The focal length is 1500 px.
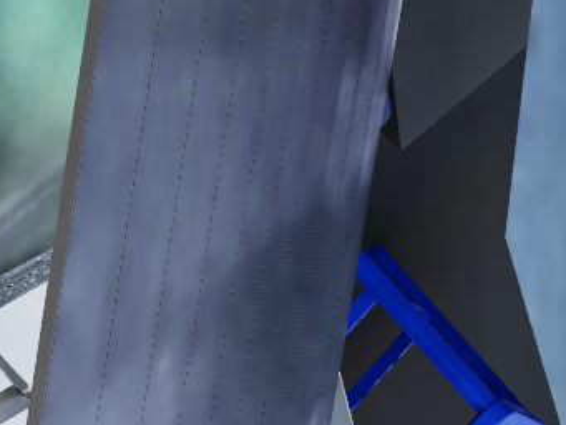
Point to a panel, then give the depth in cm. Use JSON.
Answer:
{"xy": [203, 112], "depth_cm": 14.5}

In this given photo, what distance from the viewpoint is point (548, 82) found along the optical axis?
67 millimetres

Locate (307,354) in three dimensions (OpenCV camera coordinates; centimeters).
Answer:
(0.4, 2.1, 21.8)

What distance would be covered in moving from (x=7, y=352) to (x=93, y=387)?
0.410 metres

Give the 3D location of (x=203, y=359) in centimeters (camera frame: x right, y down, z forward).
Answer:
(-0.9, 1.6, 16.2)

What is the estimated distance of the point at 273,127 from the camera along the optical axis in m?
0.173

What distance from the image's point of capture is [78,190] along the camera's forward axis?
4.55 inches

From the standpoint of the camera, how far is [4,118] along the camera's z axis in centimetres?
45.9

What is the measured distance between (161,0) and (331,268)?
0.102 meters

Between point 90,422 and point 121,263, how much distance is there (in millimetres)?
14

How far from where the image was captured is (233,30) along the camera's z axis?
14.9 centimetres

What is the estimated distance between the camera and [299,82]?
182mm

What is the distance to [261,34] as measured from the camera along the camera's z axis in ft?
0.526

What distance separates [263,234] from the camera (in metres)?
0.178
